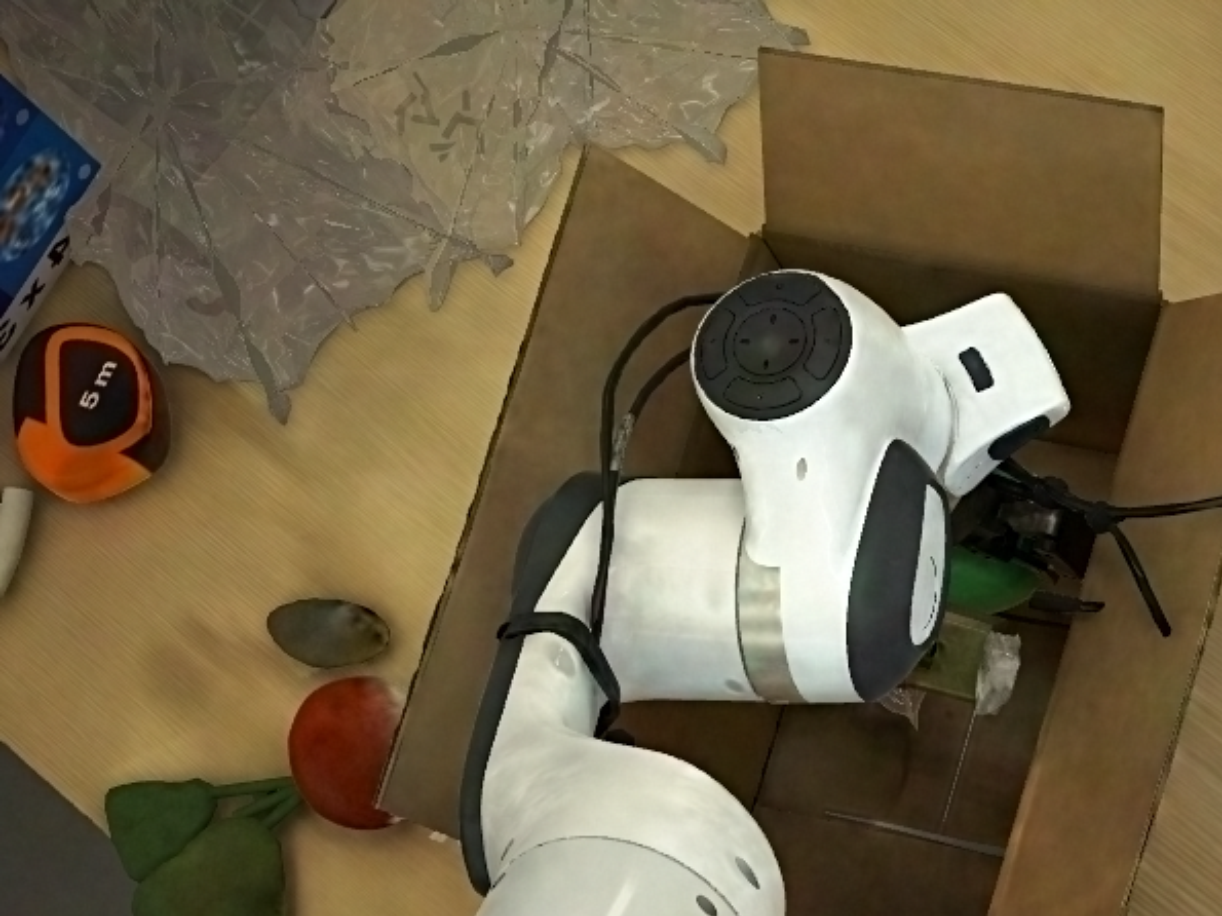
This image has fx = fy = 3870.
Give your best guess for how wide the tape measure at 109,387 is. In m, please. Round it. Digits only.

0.1

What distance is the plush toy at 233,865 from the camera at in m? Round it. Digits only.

2.1

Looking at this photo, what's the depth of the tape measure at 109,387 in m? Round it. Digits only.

2.2

